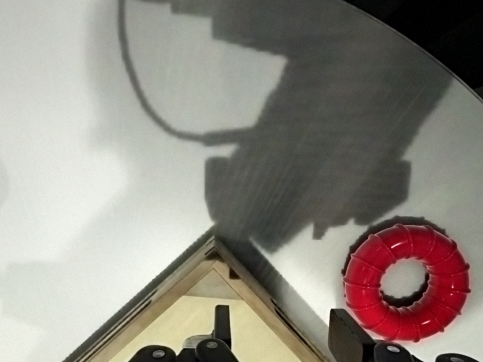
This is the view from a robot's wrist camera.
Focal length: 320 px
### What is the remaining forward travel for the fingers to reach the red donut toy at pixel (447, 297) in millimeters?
The remaining forward travel before the fingers are even with the red donut toy at pixel (447, 297) is 81 mm.

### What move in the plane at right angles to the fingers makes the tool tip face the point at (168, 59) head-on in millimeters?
In the wrist camera view, aligning the jaws with the point at (168, 59) takes a move of 69 mm to the left and 158 mm up.

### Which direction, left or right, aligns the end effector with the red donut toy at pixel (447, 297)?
Relative to the end effector, the red donut toy at pixel (447, 297) falls on the right.

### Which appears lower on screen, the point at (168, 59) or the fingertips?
The fingertips are lower in the image.

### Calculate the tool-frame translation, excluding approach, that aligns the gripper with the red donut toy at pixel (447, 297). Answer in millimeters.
To center the red donut toy at pixel (447, 297) on the tool axis, the gripper moves 144 mm to the right and 21 mm down.

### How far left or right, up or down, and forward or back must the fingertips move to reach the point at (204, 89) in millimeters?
The TCP reaches the point at (204, 89) after a tool-frame translation of 42 mm to the left, 137 mm up and 105 mm forward.

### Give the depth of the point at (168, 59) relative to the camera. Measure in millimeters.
The depth of the point at (168, 59) is 243 mm.

